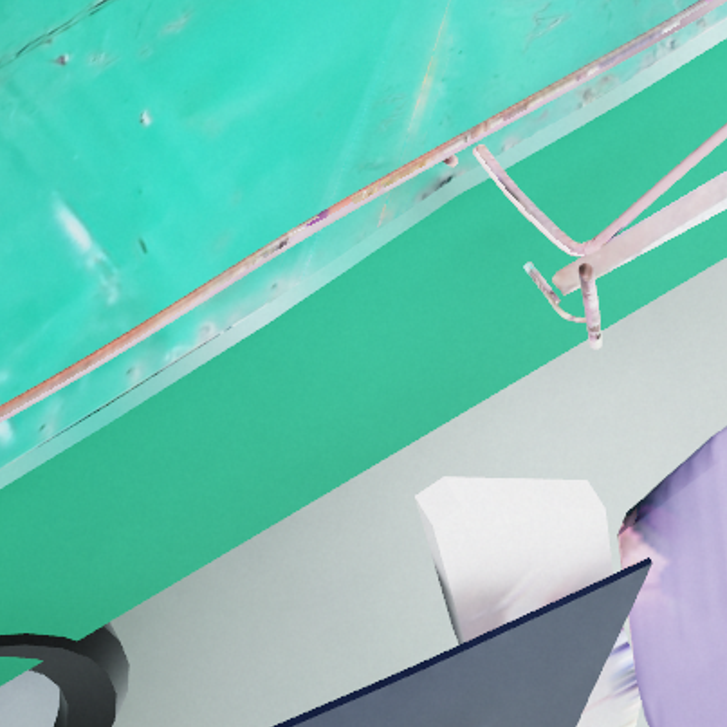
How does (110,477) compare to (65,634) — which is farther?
(65,634)

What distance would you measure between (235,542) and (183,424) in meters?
0.253

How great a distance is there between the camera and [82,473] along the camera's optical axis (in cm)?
264.9

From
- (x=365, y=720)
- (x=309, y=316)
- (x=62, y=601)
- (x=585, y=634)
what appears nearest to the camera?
(x=365, y=720)

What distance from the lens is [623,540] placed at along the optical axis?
7.973ft

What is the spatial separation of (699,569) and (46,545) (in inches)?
23.53

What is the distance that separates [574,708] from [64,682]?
683 mm

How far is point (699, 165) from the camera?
108.46 inches

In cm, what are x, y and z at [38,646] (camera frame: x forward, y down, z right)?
(285.0, 25.1, -28.8)

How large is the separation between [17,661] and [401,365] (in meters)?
0.441

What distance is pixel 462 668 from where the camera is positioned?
7.162 feet

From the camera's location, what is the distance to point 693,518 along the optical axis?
2.422 meters

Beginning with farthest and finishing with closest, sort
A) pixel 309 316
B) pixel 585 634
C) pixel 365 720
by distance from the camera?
pixel 309 316, pixel 585 634, pixel 365 720

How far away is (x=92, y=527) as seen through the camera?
273.5 cm

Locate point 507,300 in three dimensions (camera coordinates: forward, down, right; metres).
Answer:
(2.780, -0.055, 0.125)

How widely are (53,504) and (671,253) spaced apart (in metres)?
0.609

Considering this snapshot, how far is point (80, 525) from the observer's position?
2721 mm

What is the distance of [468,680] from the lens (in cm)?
221.0

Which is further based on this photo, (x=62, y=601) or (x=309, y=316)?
(x=62, y=601)

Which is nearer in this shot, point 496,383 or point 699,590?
point 699,590

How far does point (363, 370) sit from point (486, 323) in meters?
0.123

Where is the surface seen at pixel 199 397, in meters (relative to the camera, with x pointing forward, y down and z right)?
(2.645, 0.028, -0.136)

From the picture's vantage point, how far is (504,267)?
2.728 meters
